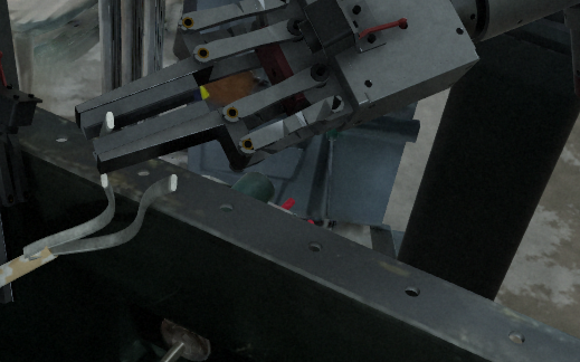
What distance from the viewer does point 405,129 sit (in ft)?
5.189

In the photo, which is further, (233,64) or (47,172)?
(47,172)

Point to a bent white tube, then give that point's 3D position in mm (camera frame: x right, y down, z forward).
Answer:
[3, 273], at (-188, 61, 510)

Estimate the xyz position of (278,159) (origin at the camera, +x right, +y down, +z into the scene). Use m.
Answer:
(-0.024, -0.045, 1.658)

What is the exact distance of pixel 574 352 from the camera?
1.502ft

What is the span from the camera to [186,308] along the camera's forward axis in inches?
21.96

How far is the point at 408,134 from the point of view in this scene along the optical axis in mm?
1589

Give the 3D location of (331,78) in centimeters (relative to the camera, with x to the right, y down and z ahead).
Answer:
(2.2, -5.5, 42.6)

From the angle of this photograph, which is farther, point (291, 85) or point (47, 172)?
point (47, 172)

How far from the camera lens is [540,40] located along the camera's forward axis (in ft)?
3.071

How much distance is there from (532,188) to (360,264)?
599mm

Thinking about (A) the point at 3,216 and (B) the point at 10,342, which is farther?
(B) the point at 10,342

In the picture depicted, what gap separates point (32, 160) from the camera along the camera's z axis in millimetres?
550

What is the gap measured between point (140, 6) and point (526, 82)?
3.036 ft

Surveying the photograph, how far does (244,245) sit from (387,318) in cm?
10.2

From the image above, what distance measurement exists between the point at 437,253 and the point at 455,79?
28.21 inches

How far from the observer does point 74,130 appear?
1.860ft

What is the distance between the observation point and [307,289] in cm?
49.1
